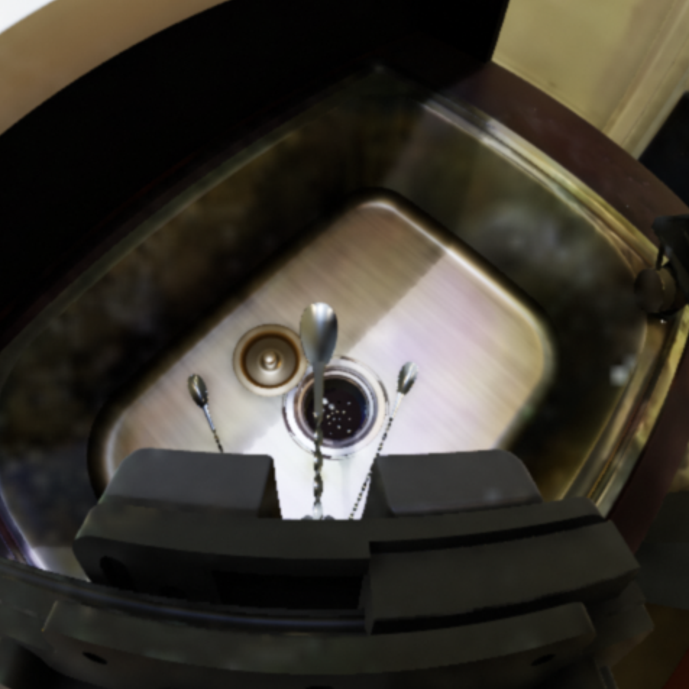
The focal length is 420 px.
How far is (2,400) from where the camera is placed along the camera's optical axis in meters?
0.254

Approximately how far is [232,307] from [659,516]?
73.7 cm

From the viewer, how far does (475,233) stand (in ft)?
1.549

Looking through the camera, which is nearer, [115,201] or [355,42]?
[115,201]

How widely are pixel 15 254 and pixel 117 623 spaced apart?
0.350 meters

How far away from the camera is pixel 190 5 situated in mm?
102

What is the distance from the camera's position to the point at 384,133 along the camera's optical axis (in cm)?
43.7

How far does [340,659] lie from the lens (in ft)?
0.085

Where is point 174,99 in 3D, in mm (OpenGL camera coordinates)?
(-138, 203, -283)

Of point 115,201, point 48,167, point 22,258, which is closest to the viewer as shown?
point 48,167

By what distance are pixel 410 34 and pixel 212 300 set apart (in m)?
0.437

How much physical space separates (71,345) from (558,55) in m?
1.748

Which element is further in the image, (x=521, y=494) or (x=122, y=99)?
(x=122, y=99)

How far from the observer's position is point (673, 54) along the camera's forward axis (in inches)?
26.27

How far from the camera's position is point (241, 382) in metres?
0.430

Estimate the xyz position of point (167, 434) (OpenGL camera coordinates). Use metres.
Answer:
(-0.190, -0.100, -0.417)

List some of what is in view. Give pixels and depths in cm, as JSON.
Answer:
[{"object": "silver bar spoon", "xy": [322, 314], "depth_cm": 22.0}, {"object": "drain stopper", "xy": [278, 362], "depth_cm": 44.8}]

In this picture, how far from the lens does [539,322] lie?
482 millimetres
